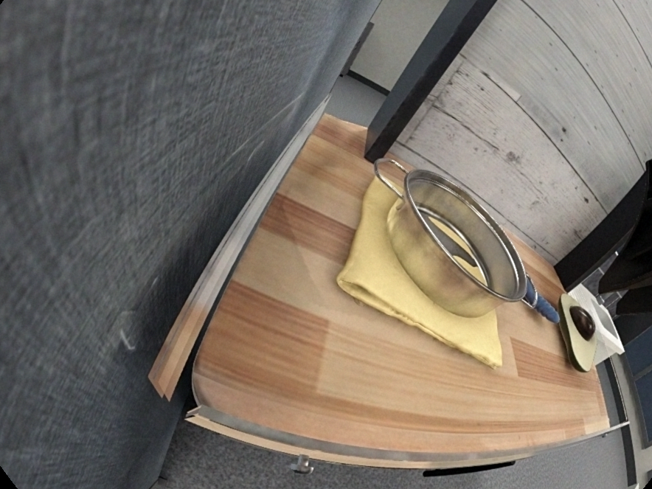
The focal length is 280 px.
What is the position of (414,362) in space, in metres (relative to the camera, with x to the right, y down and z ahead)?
(0.038, 0.052, 0.111)

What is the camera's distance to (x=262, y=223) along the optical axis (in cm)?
12.5

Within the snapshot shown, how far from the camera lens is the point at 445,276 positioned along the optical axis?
11.8cm

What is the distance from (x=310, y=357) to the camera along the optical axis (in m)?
0.094

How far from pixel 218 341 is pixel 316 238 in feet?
0.228

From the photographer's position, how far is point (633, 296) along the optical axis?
14.1 centimetres

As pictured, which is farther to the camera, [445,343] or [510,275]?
[510,275]

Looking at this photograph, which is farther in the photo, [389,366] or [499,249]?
[499,249]

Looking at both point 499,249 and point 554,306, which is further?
point 554,306

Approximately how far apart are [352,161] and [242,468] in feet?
2.128

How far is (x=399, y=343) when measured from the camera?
11.4 cm

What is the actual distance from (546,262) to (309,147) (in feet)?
1.183

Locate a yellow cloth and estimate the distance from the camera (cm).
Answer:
(376, 274), 12.2 cm

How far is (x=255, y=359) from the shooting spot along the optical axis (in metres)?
0.084

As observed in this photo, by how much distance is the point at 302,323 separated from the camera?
0.333 ft

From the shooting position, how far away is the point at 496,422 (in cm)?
10.3

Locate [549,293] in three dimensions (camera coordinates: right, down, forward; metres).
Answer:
(0.254, 0.059, 0.242)

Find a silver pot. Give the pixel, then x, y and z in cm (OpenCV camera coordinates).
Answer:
(507, 277), at (11.7, 2.2, 15.2)

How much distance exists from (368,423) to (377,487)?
0.736 meters
